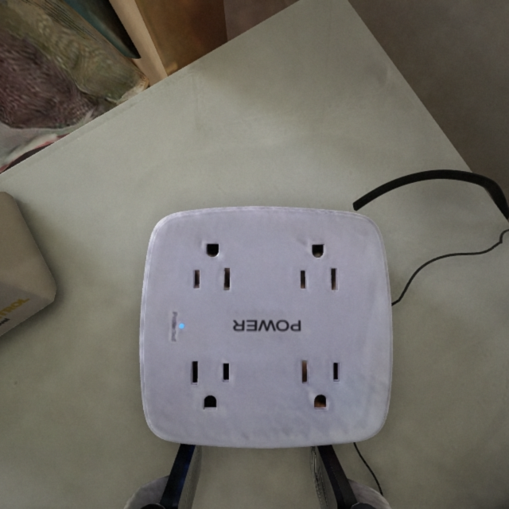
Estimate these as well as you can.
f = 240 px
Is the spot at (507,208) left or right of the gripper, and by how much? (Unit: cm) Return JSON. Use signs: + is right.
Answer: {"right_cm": 15.7}
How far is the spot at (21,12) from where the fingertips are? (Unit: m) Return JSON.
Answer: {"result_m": 0.337}
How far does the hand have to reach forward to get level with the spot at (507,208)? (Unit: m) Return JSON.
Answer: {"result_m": 0.030}
